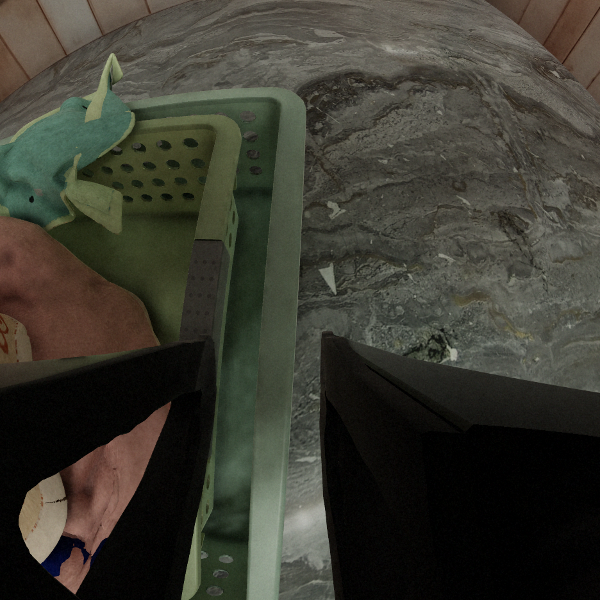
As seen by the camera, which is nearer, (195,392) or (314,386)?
(195,392)

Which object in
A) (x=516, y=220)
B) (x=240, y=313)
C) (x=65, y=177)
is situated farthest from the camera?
(x=516, y=220)

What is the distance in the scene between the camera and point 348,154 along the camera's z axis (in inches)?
8.77

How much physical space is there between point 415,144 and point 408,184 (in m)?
0.04

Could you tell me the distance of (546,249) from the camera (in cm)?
20.7

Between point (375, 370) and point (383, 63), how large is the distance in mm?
343

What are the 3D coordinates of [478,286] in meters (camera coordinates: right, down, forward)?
(0.123, -0.009, 0.198)

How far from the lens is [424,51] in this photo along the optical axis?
0.27m

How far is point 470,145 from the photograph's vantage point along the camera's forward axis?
0.757ft

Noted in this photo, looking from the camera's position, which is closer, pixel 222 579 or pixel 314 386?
pixel 222 579

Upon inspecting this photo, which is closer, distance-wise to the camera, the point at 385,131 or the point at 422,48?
the point at 385,131

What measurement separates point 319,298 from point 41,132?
19.3 cm

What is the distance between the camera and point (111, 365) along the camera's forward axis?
0.03 metres

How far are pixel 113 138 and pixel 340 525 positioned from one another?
16.7 centimetres

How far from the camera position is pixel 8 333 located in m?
0.09

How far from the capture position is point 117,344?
0.14 m

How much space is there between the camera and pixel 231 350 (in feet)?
0.61

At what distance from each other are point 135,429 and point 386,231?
18.7cm

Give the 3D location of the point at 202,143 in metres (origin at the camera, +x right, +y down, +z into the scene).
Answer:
(-0.047, -0.076, 0.138)

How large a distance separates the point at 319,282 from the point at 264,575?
159 millimetres

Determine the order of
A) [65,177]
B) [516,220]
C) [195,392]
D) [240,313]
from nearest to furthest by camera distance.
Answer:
[195,392] → [65,177] → [240,313] → [516,220]

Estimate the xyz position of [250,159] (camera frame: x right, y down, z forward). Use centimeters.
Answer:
(-3.0, -8.5, 18.0)

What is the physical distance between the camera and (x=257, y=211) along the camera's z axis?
0.21 meters
